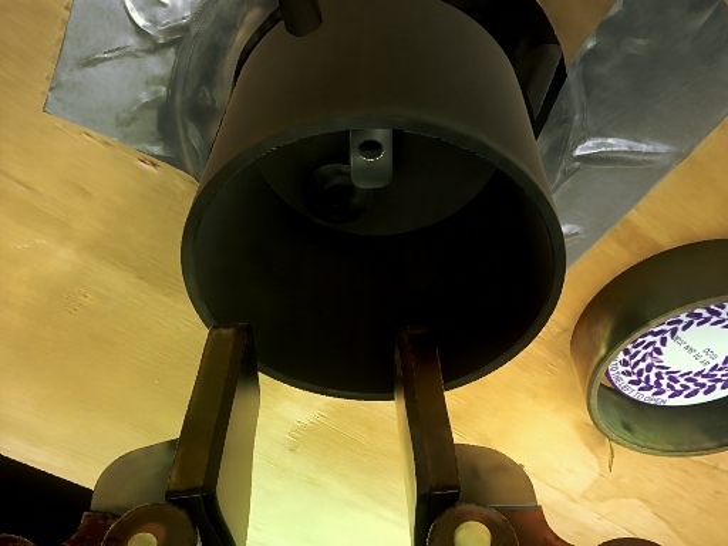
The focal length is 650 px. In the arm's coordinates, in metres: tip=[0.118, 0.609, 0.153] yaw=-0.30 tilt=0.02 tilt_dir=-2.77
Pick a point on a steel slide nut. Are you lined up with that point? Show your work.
Steel slide nut: at (377, 171)
Where the gripper would land: (342, 147)
Error right in the picture ≈ 0.009 m
Error up in the picture ≈ -0.003 m
Picture right, in the arm's axes = (cos(yaw), sin(yaw)) = (cos(-0.30), sin(-0.30)) = (0.955, -0.296)
Picture up, in the arm's axes = (-sin(yaw), cos(yaw)) = (0.296, 0.955)
Move = error right × picture right + error up × picture up = 0.009 × (0.955, -0.296) + (-0.003) × (0.296, 0.955) = (0.008, -0.006) m
New position = tip + move = (0.118, 0.609) + (0.008, -0.006) = (0.126, 0.603) m
Length of the move = √(0.008² + (-0.006)²) = 0.010 m
Lined up (within 0.02 m)? 0.010 < 0.02, so yes
